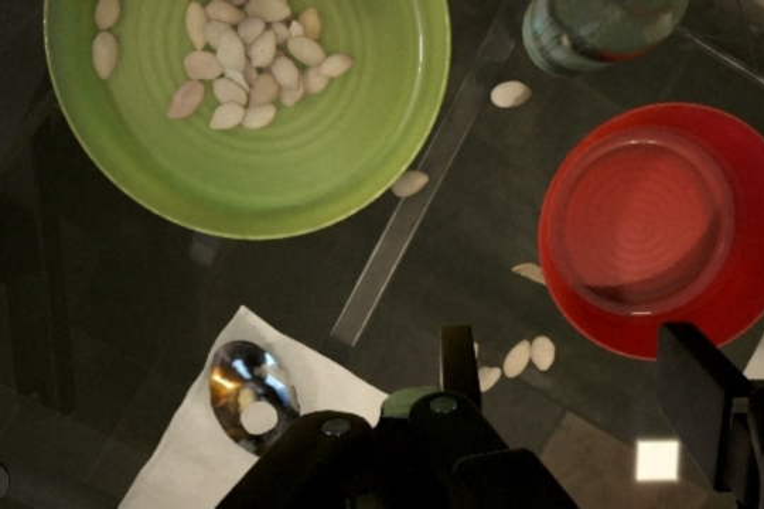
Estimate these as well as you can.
Prompt: To get the tool pointing straight at the silver spoon near (244, 362), which way do I go and by how much (centimeters)? Format: JSON Positive means right and up.
Response: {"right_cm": -12.6, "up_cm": -8.2}

Prompt: To get the tool pointing straight at the pumpkin seed near (268, 40), which way do I go and by how much (centimeters)? Format: JSON Use signs: + is right and up.
Response: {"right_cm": -10.7, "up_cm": 7.4}

Prompt: To get the tool pointing straight at the green plate near (388, 92), which way do I go and by how much (centimeters)? Format: JSON Use signs: + is right and up.
Response: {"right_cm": -5.1, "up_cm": 4.9}

Prompt: To get the tool pointing straight at the spot at pixel (174, 468), which way do I go and by how much (centimeters)? Format: JSON Positive means right and up.
Response: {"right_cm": -17.0, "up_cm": -14.6}

Prompt: To get the tool pointing straight at the spot at pixel (108, 30), which way do I go and by how much (centimeters)? Format: JSON Count right and up as positive.
Response: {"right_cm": -18.6, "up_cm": 7.8}

Prompt: How far apart are the fingertips and the red bowl near (604, 233) (centimeters)? Format: JSON
Response: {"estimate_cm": 20.1}

Prompt: Determine the axial distance between the fingertips and the silver spoon near (244, 362). Give it in centimeters. Format: JSON
Response: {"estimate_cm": 16.9}

